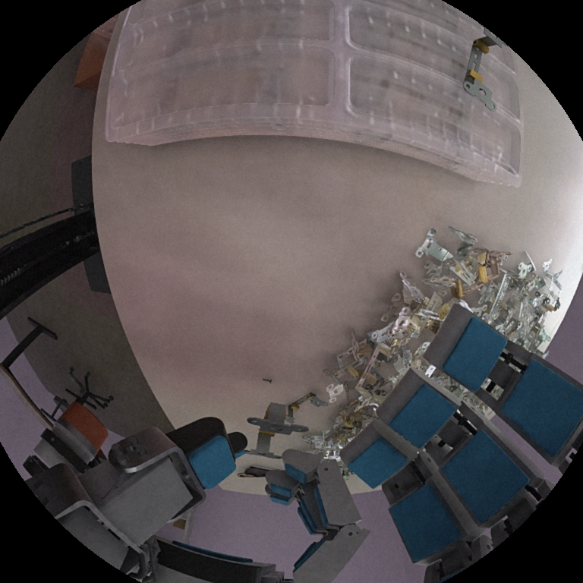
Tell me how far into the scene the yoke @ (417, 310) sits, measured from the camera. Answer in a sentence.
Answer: From the lens, the yoke @ (417, 310) is about 200mm away.
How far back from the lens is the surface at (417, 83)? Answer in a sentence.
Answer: The photo places the surface at (417, 83) at a depth of 88mm.
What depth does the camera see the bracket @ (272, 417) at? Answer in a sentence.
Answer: The camera's distance to the bracket @ (272, 417) comes out to 120mm.
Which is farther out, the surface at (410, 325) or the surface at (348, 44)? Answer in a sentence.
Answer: Comparing the surface at (410, 325) with the surface at (348, 44), the object at greater depth is the surface at (410, 325).
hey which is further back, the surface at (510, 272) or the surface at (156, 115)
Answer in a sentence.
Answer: When the surface at (510, 272) and the surface at (156, 115) are compared by camera distance, the farther is the surface at (510, 272).
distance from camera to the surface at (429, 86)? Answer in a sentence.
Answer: In this image, the depth of the surface at (429, 86) is roughly 88mm.
